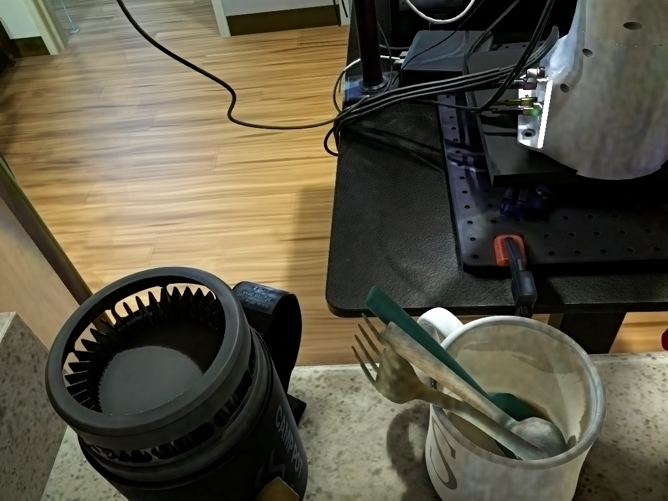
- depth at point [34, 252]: 45.1 centimetres
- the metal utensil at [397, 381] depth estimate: 29.2 centimetres
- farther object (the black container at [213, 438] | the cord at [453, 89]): the cord
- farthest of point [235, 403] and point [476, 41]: point [476, 41]
